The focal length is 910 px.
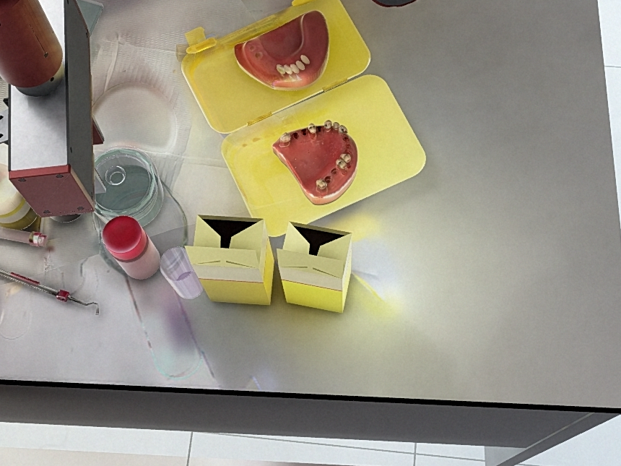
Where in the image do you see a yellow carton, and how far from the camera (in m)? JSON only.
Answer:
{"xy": [322, 251], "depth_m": 0.728}

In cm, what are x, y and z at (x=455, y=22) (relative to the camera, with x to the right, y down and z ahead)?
(14.8, -21.4, 93.3)

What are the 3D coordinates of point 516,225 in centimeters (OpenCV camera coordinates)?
(19.4, -0.7, 85.9)

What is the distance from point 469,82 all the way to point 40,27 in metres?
0.468

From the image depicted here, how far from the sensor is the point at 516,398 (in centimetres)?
80.6

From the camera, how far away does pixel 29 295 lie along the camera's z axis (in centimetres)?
85.3

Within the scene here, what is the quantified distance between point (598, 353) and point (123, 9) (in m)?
0.584

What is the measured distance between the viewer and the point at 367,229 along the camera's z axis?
863mm

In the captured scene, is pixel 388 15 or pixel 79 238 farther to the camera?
pixel 388 15

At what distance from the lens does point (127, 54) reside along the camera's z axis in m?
0.934

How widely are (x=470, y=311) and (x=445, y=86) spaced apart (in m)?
0.231

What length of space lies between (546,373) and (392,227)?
0.635 ft

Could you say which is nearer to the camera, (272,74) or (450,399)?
(450,399)

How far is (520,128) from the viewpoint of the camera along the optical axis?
0.891m

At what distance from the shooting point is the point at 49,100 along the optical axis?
2.096ft

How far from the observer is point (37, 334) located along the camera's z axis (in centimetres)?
84.0

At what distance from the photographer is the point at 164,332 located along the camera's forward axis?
836 mm

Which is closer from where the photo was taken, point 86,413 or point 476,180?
point 476,180
